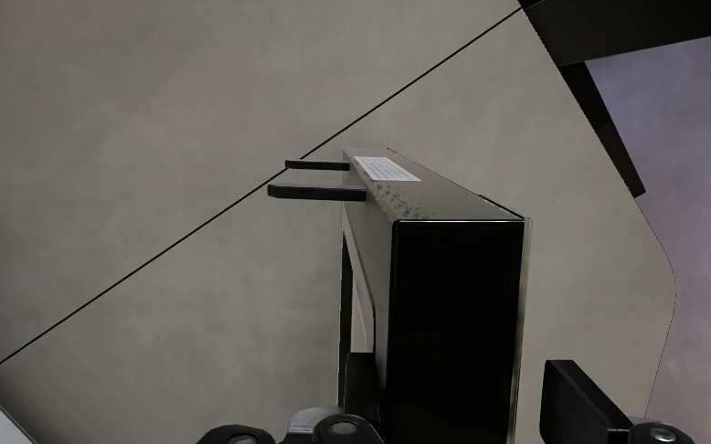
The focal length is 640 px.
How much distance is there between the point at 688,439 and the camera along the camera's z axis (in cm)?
12.0

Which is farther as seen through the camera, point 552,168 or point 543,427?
point 552,168

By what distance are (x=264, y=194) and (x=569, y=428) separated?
0.312m

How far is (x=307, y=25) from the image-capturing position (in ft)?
1.358

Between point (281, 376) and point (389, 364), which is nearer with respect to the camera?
point (389, 364)

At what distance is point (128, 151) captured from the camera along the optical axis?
421mm

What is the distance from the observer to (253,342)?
0.448 m

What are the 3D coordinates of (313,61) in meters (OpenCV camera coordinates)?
(-0.028, -0.105, 0.418)

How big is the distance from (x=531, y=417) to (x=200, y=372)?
0.243 metres

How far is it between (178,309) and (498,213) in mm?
343

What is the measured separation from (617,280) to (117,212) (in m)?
0.351

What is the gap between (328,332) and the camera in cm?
45.0

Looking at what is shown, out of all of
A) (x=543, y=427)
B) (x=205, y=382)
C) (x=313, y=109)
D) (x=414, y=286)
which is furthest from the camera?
(x=205, y=382)

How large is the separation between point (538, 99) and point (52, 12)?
321 mm

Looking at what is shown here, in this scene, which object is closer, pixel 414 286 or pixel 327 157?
pixel 414 286

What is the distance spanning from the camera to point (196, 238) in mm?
433

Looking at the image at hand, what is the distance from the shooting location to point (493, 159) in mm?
436

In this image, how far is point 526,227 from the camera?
0.134m

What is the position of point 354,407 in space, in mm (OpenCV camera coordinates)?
(0, 39, 134)

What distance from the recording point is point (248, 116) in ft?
1.383

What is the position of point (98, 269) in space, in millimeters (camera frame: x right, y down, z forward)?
(-177, 32, 433)

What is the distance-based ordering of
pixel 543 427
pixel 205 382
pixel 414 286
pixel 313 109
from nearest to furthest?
pixel 414 286 → pixel 543 427 → pixel 313 109 → pixel 205 382

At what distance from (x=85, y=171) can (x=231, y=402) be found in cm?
19.0
